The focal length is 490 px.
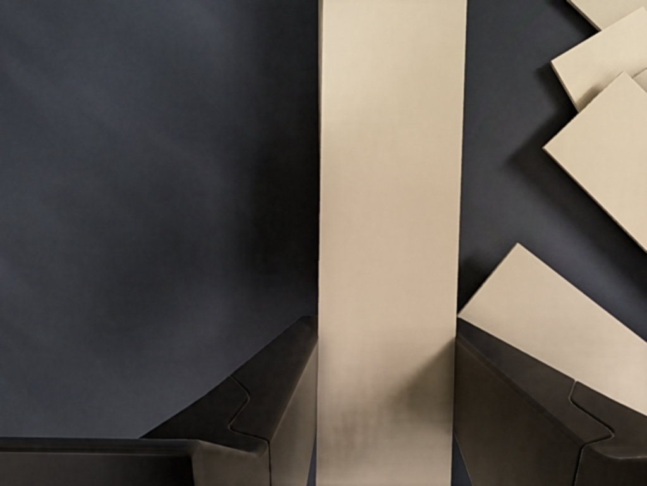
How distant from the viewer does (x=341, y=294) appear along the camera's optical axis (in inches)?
3.66

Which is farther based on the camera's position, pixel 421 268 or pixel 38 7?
pixel 38 7

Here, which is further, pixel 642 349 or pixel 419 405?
pixel 642 349

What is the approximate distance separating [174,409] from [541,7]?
15.5 centimetres

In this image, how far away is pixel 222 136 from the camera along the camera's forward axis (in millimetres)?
142

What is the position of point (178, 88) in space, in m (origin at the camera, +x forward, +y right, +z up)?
(0.142, -0.042, 0.045)

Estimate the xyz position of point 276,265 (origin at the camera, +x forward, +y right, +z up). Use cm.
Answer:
(14.2, -1.4, -0.7)

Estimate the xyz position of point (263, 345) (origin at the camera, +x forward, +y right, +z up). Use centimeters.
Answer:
(14.4, -1.8, -3.0)

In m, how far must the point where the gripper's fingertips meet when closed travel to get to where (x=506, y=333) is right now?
0.04

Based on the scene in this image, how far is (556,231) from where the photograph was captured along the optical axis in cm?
13.6

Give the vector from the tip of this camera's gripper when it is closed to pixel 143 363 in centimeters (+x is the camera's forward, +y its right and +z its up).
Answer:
(3.8, -6.5, -1.5)

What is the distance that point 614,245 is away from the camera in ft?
0.44

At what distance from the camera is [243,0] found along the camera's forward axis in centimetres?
13.9

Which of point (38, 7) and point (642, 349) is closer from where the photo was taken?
point (642, 349)

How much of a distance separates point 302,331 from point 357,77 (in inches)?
1.92

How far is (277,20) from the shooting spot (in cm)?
13.9

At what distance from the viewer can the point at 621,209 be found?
0.12 metres

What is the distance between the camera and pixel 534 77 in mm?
134

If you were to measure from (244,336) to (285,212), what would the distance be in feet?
0.13

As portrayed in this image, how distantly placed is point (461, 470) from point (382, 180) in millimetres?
96

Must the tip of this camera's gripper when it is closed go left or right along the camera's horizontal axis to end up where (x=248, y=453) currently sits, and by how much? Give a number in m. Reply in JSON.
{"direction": "left", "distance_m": 0.018}

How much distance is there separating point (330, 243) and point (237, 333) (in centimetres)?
6.4

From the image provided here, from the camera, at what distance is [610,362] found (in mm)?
121

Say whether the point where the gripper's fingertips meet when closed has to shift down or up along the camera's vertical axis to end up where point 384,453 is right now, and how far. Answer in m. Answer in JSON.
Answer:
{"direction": "down", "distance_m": 0.019}

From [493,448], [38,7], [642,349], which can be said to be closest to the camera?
[493,448]

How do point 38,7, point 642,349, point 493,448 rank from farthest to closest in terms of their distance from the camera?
point 38,7
point 642,349
point 493,448

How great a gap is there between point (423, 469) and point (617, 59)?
0.370ft
